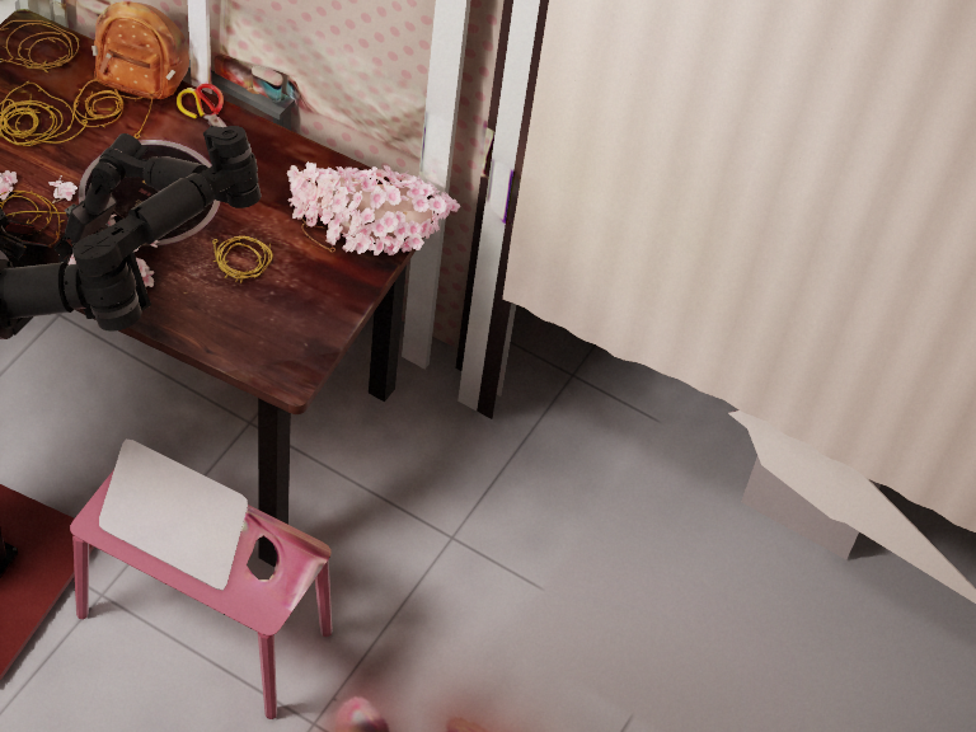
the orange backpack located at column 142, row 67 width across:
22cm
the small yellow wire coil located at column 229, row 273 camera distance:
432cm
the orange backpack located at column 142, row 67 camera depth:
454cm
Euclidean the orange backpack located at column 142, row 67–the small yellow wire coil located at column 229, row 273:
57cm
